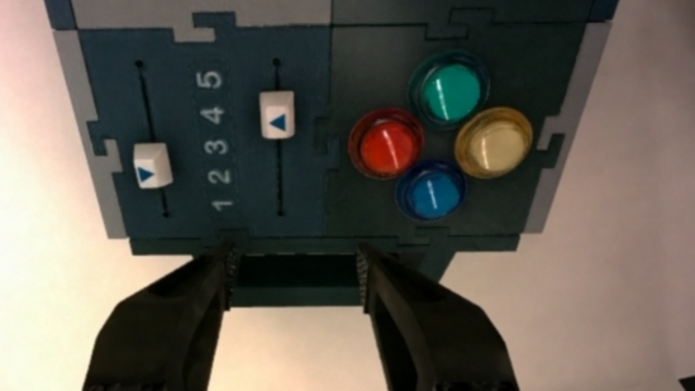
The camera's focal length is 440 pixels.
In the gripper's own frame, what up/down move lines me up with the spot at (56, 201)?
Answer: down 43 mm
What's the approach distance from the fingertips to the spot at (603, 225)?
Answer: 115 mm
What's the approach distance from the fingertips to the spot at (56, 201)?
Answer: 115 mm
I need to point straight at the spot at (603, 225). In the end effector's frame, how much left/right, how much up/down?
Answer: right 223 mm, down 63 mm
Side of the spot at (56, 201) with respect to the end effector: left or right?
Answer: left
